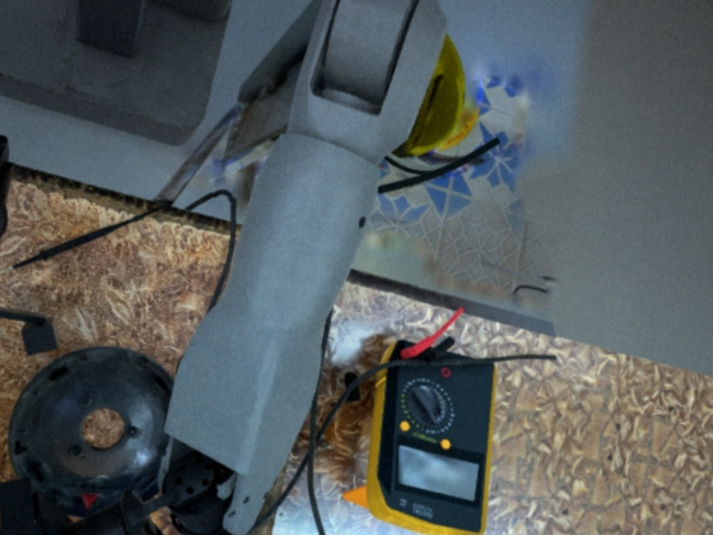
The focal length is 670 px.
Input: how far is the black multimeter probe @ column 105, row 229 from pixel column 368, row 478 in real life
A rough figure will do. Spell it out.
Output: Thirty-six centimetres
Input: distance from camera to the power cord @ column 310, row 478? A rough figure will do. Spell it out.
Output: Seventy centimetres
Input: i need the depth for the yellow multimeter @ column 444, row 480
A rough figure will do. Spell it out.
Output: Sixty-seven centimetres
